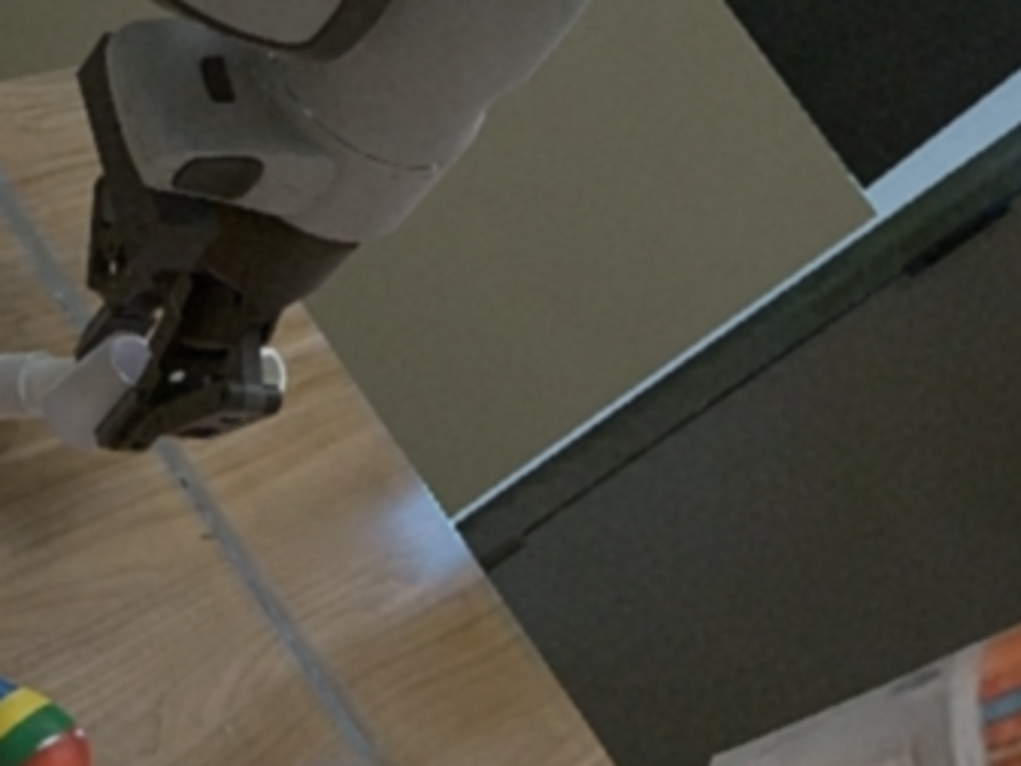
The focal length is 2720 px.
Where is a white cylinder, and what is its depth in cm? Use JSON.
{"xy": [77, 419], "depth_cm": 113.1}
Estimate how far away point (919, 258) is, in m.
2.718
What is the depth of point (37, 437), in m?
1.471
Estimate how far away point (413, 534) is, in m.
1.671
